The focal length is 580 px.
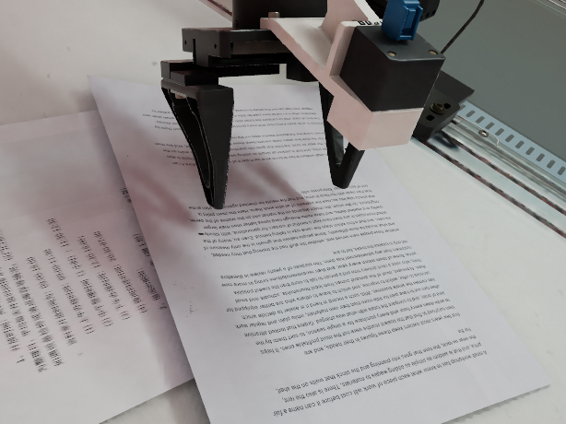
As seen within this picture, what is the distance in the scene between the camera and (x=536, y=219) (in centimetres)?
47.1

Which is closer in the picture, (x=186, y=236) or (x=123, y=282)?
(x=123, y=282)

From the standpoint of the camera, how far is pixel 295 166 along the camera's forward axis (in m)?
0.42

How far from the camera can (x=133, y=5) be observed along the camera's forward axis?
525 mm

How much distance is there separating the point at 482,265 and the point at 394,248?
0.07m

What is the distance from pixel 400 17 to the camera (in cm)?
23.1

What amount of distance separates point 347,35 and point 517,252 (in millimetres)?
254

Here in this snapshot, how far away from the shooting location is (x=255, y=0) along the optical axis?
29.5 centimetres

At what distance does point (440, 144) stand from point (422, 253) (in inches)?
6.17

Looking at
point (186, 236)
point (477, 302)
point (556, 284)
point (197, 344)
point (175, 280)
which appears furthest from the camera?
point (556, 284)

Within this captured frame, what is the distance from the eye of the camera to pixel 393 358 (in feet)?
1.05

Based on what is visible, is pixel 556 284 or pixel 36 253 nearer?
pixel 36 253

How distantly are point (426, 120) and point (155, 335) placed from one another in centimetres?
32.0

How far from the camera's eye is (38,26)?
45.8 cm

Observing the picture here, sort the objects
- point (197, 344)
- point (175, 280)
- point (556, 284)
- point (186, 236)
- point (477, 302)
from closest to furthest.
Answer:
point (197, 344) < point (175, 280) < point (186, 236) < point (477, 302) < point (556, 284)

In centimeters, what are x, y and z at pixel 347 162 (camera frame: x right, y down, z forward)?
(4.0, -3.1, 36.0)

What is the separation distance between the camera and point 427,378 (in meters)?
0.32

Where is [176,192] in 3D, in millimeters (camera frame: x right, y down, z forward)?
(-66, -12, 356)

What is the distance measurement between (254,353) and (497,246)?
22.0 centimetres

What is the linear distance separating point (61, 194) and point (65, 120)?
72 millimetres

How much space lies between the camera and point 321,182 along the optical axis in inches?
16.20

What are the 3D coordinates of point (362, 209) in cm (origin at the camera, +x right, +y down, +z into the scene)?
(5.5, -0.2, 40.3)

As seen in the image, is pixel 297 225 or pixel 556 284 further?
pixel 556 284
